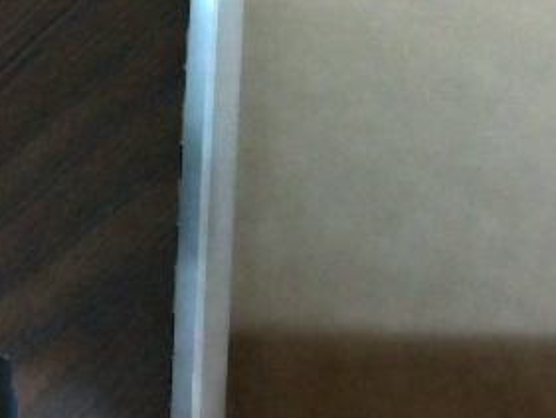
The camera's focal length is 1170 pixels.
> 12 cm — is point (323, 191) closer than that to the camera? Reply YES or NO.
NO
> How far away does point (250, 205) sit from the point where this was shot, in cm?
About 21.5 cm
> Depth to point (117, 0), please. Report lengths in cm.
About 22.2 cm
> Say the depth of point (323, 177). Report lengths in cm.
About 21.6 cm
> Q: distance between point (165, 167) and point (252, 280), in cm?
About 2.7 cm
> Based on this photo, what's the distance between point (323, 191) and point (250, 205), in cm?
About 1.4 cm
> how far between point (323, 177) and point (483, 359)
Report lengths in cm.
About 4.4 cm
